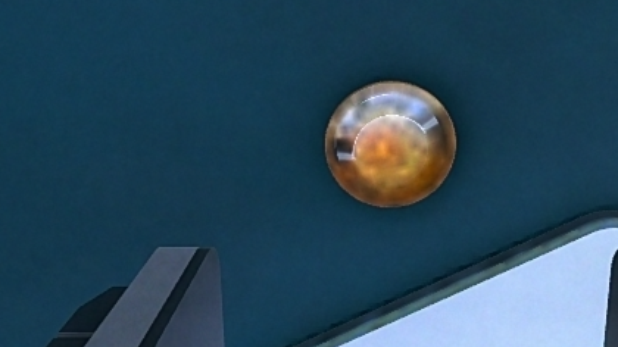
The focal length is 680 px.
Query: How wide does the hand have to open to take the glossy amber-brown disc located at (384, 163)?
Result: 30 mm.
